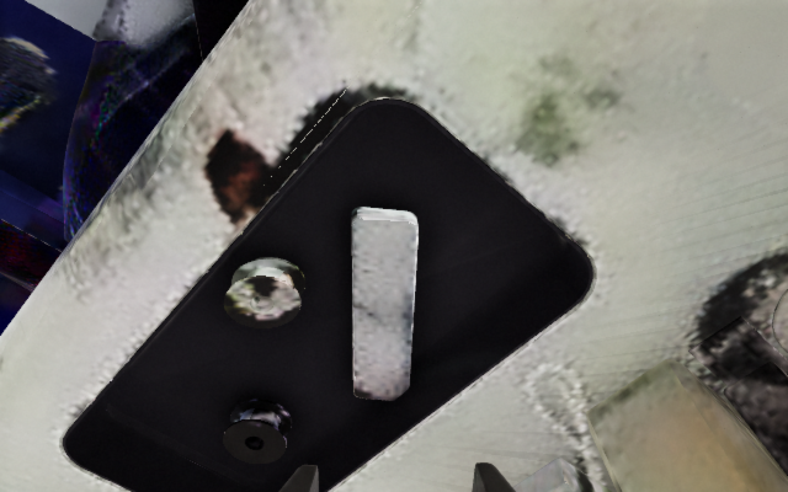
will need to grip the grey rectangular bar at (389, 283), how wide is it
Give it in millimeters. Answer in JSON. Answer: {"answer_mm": 16}
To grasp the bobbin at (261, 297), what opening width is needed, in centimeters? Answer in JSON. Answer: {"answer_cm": 1.7}
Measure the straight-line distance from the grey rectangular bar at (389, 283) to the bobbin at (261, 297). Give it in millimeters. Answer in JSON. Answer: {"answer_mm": 33}
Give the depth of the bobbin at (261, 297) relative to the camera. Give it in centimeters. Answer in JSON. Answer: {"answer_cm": 15.0}
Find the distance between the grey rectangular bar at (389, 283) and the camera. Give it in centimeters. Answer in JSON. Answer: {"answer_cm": 14.5}
